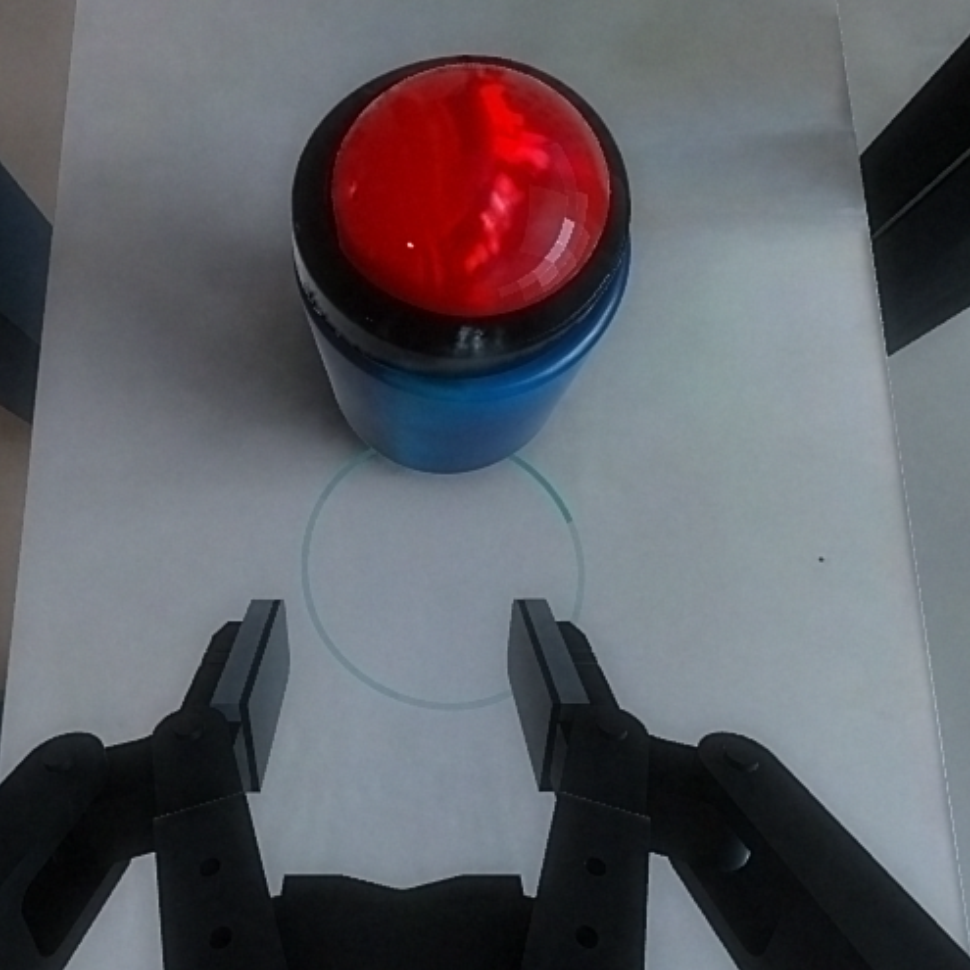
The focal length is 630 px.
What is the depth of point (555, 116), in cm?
16.9
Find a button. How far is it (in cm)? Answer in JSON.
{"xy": [406, 251], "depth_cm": 16.8}
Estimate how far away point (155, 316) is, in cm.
29.1
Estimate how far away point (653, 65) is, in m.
0.310
